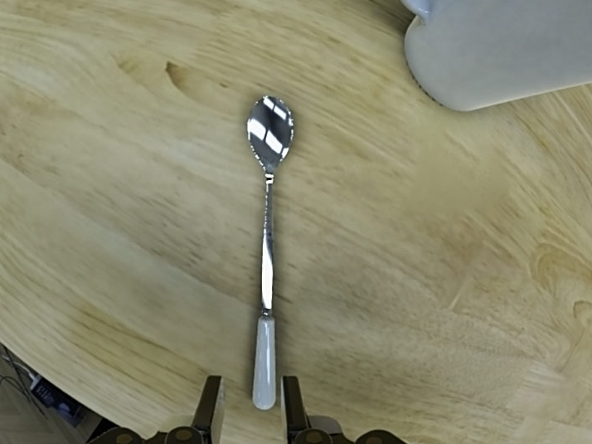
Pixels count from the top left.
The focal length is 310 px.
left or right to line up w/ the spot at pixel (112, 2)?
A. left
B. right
A
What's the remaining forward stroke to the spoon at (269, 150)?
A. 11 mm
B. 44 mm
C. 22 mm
B
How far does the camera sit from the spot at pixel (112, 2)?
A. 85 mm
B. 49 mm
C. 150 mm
C
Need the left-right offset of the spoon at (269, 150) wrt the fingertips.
right: 8 mm
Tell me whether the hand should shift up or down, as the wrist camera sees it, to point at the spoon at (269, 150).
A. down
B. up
B
